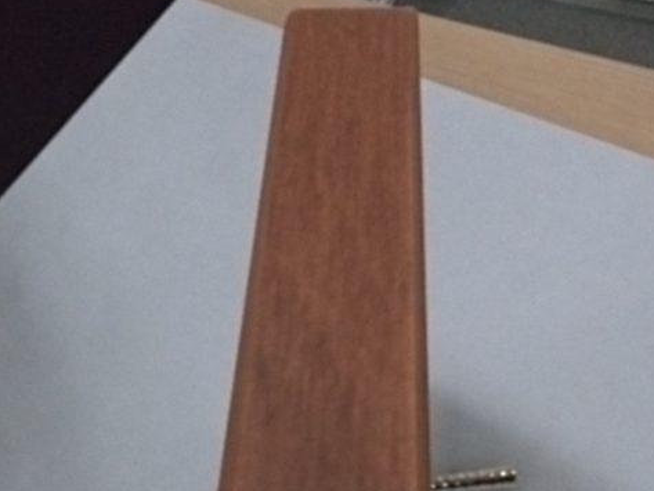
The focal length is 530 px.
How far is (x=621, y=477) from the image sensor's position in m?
0.183

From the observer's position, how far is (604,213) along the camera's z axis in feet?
0.789

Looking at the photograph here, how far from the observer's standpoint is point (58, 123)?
1433 mm

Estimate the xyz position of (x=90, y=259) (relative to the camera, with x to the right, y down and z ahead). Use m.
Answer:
(-0.184, 0.015, 0.460)

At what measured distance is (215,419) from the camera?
12.10 inches

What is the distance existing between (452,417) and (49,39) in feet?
4.595

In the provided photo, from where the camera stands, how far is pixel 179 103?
510 mm

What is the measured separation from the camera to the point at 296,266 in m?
0.062

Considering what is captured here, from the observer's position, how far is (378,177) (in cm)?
6.8

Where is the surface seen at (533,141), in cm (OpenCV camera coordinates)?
(11.5, -5.5, 28.4)

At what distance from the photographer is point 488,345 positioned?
0.786 ft

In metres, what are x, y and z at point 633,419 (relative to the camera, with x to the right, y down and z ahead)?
(0.124, 0.070, 0.191)

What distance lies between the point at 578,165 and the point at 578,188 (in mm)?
14

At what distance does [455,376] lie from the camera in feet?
0.790
